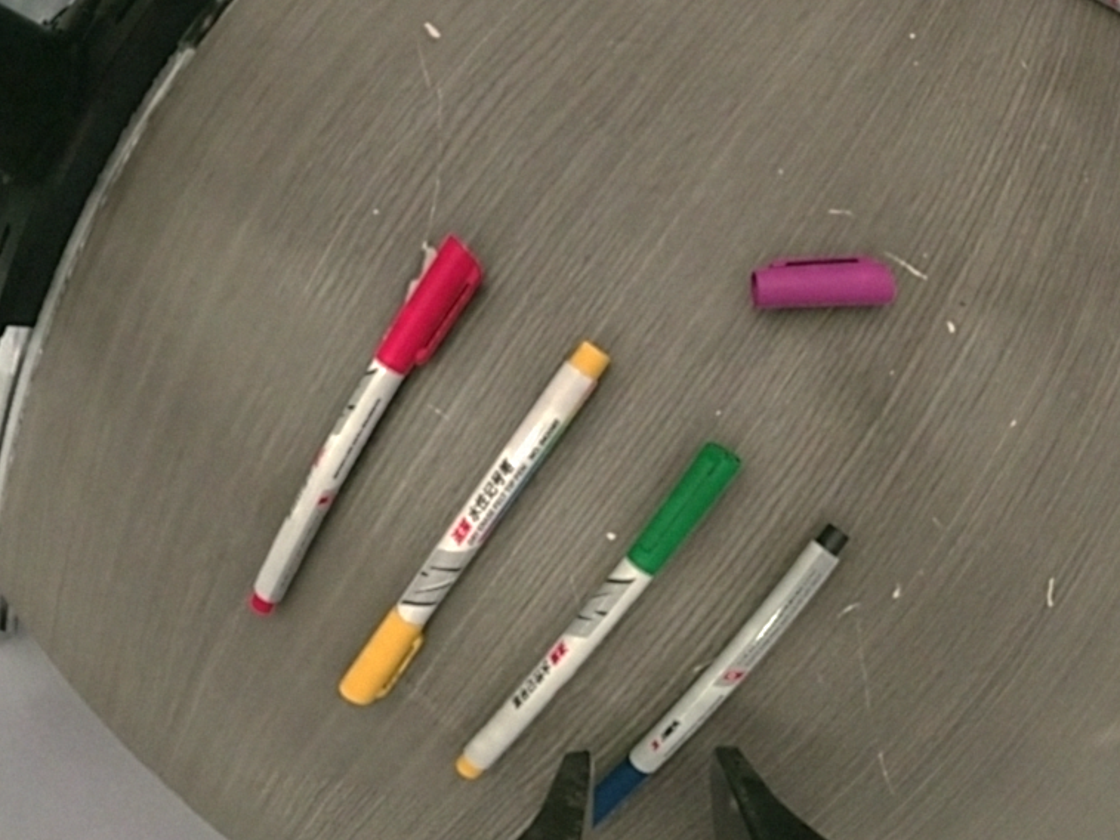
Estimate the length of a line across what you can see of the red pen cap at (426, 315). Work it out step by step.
Real size ≈ 4.0 cm
Edges: (391, 371), (468, 251)
Size in the image = √((468 - 391)² + (371 - 251)²) = 143 px
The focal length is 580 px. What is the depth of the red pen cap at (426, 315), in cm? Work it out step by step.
Distance from the camera = focal length · real size / size in the image = 580 · 4.0 / 143 = 16.2 cm
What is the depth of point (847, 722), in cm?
16.8
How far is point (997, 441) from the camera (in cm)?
16.3
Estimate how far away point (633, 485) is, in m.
0.167
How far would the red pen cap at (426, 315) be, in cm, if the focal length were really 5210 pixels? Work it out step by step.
Distance from the camera = focal length · real size / size in the image = 5210 · 4.0 / 143 = 145.7 cm
